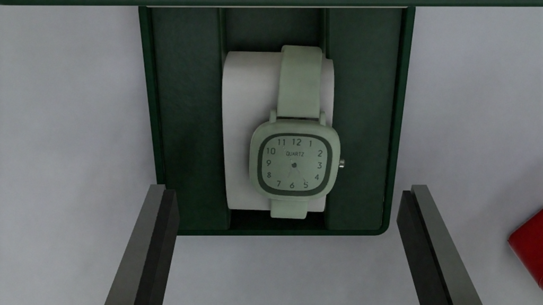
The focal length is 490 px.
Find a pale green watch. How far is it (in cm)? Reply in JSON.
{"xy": [311, 163], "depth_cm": 18.8}
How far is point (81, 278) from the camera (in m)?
0.283
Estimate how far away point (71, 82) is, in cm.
23.6
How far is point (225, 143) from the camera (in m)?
0.195
